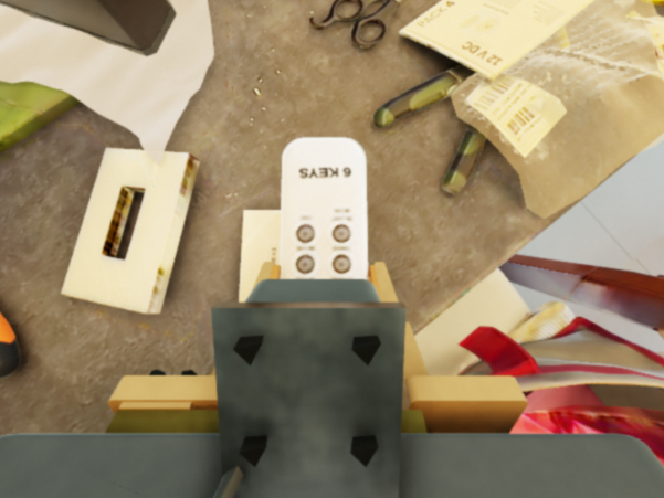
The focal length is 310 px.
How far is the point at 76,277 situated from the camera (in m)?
0.21

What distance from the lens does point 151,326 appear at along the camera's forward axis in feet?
0.73

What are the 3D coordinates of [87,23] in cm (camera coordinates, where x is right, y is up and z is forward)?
(-17.4, 16.1, 21.2)

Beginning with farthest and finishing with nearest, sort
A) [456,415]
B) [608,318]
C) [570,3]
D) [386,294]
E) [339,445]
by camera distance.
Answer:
[608,318] → [570,3] → [386,294] → [456,415] → [339,445]

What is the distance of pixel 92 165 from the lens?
0.766 ft

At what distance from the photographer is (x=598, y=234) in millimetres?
988

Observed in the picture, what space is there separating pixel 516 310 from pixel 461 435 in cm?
51.8

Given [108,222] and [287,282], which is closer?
[287,282]

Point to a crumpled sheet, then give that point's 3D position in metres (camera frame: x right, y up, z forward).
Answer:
(154,101), at (-0.131, 0.109, 0.222)

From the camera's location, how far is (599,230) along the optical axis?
0.99m

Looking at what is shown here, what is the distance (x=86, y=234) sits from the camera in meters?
0.21

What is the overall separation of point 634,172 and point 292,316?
4.605 ft

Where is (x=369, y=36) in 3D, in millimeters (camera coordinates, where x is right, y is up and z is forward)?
(30, 174, 244)

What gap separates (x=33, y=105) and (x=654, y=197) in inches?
58.25

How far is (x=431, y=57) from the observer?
9.55 inches

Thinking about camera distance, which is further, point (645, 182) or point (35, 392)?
point (645, 182)

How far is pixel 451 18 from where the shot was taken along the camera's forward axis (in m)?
0.23

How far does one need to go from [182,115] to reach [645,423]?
453 mm

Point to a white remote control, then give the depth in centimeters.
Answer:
[337, 243], 13.3 centimeters
